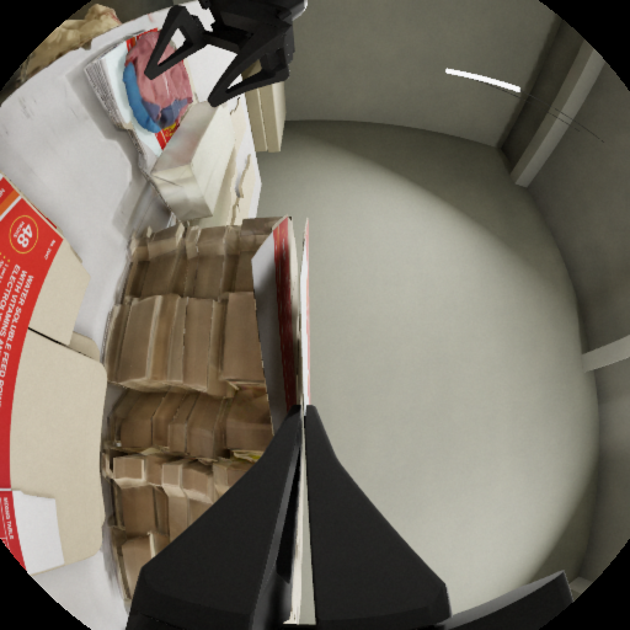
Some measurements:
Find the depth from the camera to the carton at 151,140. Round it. ~0.30 m
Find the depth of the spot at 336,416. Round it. ~1.31 m
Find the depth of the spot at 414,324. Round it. ~1.49 m
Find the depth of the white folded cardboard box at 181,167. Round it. ~0.32 m
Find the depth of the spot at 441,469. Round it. ~1.18 m
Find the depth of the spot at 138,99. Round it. ~0.21 m
